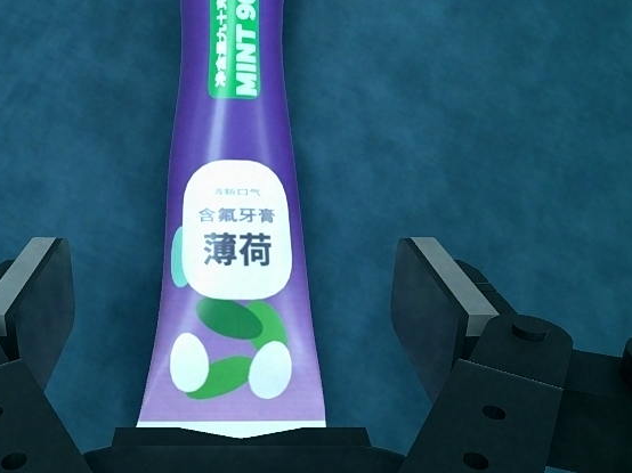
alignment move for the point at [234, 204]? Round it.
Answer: Right by 0 centimetres; up by 1 centimetre
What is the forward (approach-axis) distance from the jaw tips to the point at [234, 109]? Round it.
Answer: ~3 centimetres
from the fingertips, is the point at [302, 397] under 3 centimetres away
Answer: No
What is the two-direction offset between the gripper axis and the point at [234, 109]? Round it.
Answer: Right by 0 centimetres; up by 3 centimetres
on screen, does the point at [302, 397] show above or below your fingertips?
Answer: Below
